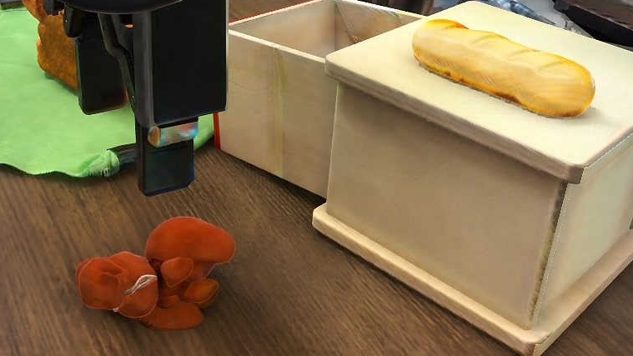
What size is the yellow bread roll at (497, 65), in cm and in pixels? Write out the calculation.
Actual span ≈ 9.7 cm
Edges: (412, 36), (592, 99)
Span in the image = √((592 - 412)² + (99 - 36)²) = 191 px
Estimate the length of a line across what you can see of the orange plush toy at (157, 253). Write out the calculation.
Actual span ≈ 5.2 cm
Edges: (134, 317), (170, 218)
Span in the image = √((170 - 134)² + (317 - 218)²) = 105 px
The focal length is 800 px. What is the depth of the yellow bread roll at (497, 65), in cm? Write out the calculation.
Distance = focal length × actual span / span in the image = 800 × 9.7 / 191 = 40.6 cm
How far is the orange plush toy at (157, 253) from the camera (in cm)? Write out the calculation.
Distance = focal length × actual span / span in the image = 800 × 5.2 / 105 = 39.6 cm
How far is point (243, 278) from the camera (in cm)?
43.1
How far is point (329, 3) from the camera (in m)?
0.58
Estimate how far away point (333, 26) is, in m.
0.59
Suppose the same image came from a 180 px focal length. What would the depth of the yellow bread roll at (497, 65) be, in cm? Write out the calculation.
Distance = focal length × actual span / span in the image = 180 × 9.7 / 191 = 9.1 cm
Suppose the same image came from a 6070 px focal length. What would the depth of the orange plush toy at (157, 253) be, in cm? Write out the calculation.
Distance = focal length × actual span / span in the image = 6070 × 5.2 / 105 = 300.6 cm
